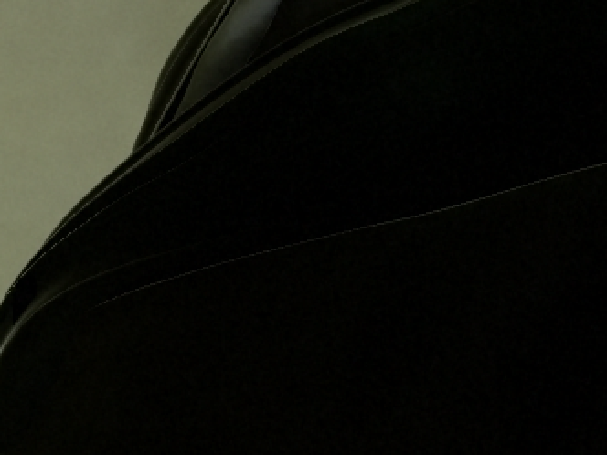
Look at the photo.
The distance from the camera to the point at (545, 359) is 21 cm.
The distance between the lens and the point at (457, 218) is 21 cm.
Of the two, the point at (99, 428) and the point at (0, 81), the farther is the point at (0, 81).
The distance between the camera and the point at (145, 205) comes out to 23 cm.
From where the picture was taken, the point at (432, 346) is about 21 cm away.
